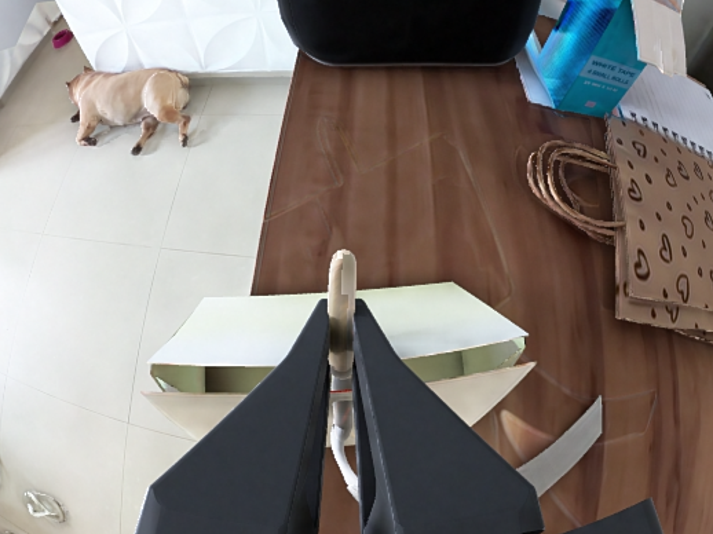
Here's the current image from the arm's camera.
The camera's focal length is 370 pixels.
Please tell me whether pixel [348, 398] or the open blue carton at [600, 55] is farther from the camera.
the open blue carton at [600, 55]

Can you tell me which is farther away, pixel [79, 172] or pixel [298, 300]?
pixel [79, 172]

So is the brown paper bag at [712, 324] further from the camera than 7 centimetres, would you say? True or false?
true

the camera and pixel [114, 353] less than 200 centimetres apart? True or false?
true

